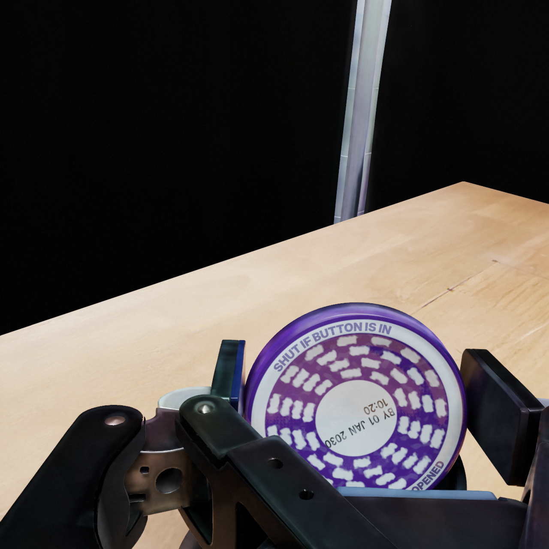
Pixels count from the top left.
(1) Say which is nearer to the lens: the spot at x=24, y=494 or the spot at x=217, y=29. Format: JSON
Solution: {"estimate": "spot at x=24, y=494"}
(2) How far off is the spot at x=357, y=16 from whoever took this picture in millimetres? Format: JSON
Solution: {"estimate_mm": 1645}
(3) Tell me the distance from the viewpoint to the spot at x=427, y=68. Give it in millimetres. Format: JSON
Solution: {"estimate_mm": 755}
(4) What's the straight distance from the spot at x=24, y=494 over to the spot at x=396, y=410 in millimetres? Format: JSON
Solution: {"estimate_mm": 103}
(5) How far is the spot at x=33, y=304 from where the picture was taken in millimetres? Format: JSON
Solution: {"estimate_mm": 644}
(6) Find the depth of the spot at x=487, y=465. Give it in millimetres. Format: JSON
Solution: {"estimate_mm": 257}
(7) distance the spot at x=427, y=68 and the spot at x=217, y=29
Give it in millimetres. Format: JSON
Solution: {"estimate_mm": 301}
